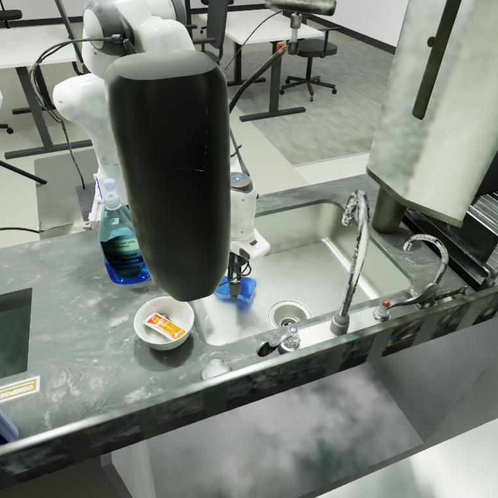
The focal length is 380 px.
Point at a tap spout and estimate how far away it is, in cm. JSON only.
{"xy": [356, 262], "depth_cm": 63.2}
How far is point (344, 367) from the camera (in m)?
0.73
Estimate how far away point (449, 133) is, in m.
0.49
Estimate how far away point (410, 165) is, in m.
0.55
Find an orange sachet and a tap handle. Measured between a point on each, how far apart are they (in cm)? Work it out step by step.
Orange sachet: pixel (157, 320), depth ~ 77.9 cm
Tap handle: pixel (428, 292), depth ~ 75.5 cm
Offset in the image plane ~ 55.1 cm
Depth offset = 77.9 - 75.5 = 2.4 cm
Straight-line distance = sqrt(offset in the image plane**2 + depth offset**2) = sqrt(55.1**2 + 2.4**2) = 55.2 cm
